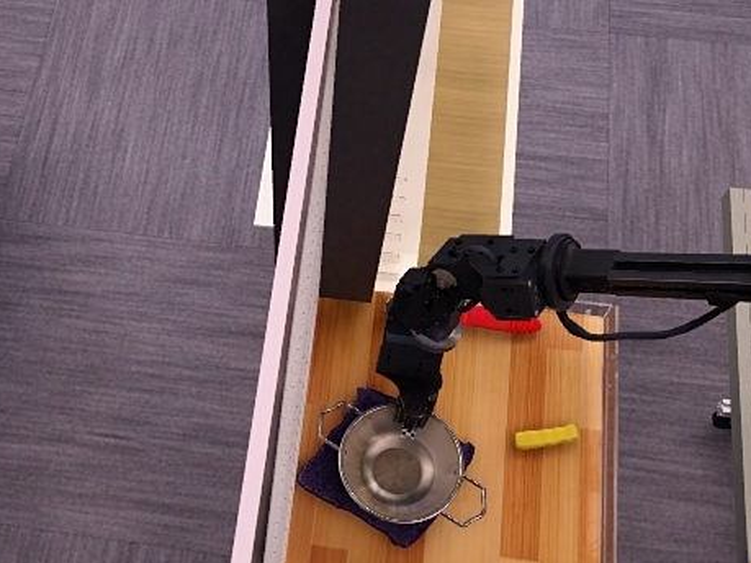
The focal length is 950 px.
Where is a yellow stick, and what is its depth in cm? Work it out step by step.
Position in the image: (535, 441)
Opposite edges: (513, 441), (577, 432)
Size in pixels = √((577 - 513)² + (441 - 432)²) = 65 px
True size ≈ 5.3 cm
Depth = focal length × true size / size in pixels = 950 × 5.3 / 65 = 77.5 cm
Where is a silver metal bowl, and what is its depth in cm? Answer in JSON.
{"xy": [426, 488], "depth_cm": 76.8}
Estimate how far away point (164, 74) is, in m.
1.680
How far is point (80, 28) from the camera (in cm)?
172.5
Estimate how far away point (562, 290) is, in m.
0.589
